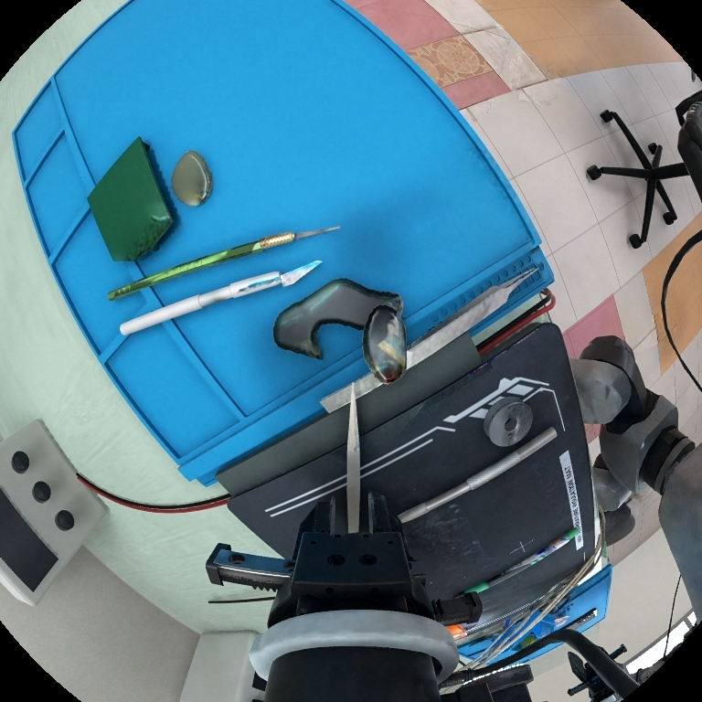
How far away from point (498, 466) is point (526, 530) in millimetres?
100

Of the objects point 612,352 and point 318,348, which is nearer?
point 318,348

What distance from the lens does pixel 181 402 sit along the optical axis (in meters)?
0.185

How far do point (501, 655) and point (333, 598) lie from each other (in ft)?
2.369

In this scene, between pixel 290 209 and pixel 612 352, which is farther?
pixel 612 352

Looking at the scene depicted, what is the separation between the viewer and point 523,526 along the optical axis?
0.196 m

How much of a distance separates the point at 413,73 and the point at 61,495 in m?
0.455

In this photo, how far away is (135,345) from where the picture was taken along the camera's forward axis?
6.88 inches

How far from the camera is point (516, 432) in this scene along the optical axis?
0.522 ft

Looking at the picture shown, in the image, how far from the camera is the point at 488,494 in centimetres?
18.3

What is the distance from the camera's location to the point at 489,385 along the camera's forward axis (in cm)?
16.0

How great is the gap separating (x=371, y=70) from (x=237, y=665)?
0.619 meters

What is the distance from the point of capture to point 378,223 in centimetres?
15.5

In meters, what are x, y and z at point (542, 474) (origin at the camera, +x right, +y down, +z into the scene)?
(0.140, 0.091, 0.180)

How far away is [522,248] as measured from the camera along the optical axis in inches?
6.06

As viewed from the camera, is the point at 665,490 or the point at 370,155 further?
the point at 665,490

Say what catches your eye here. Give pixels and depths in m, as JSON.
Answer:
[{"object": "green angular block", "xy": [126, 230], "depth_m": 0.141}, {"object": "steel tweezers", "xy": [497, 298], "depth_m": 0.153}, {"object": "craft knife", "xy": [131, 324], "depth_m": 0.161}, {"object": "black office chair", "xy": [605, 170], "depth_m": 0.692}, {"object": "fine tweezers", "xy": [356, 466], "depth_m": 0.170}]

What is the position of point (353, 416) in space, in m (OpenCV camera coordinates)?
(0.001, 0.035, 0.161)
